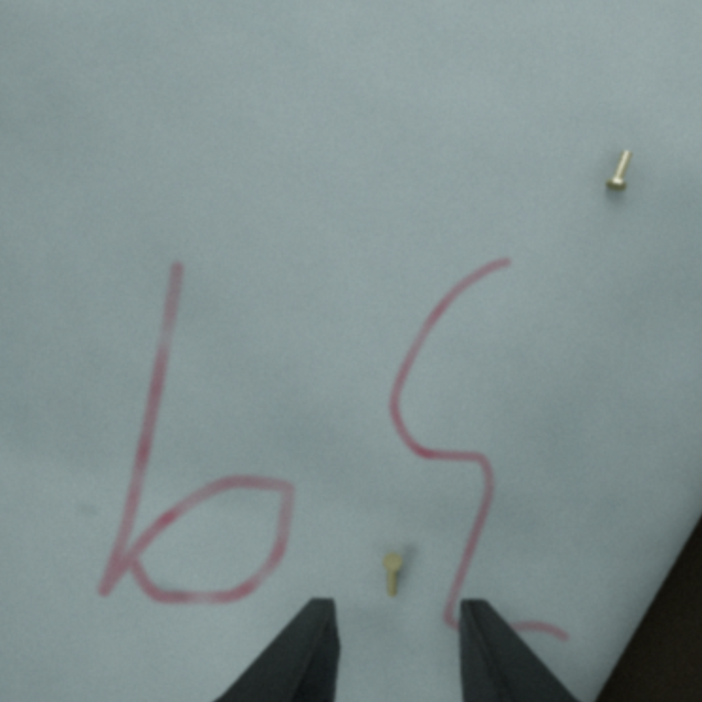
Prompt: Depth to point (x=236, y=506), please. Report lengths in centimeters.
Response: 12.2 centimeters

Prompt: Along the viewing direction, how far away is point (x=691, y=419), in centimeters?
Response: 10.6 centimeters

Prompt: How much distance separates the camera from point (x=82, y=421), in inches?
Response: 4.8 inches

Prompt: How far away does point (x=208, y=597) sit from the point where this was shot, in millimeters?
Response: 129 millimeters

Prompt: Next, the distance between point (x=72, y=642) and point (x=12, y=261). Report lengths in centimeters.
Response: 9.2 centimeters

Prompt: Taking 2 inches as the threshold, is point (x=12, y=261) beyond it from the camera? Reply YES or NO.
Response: YES

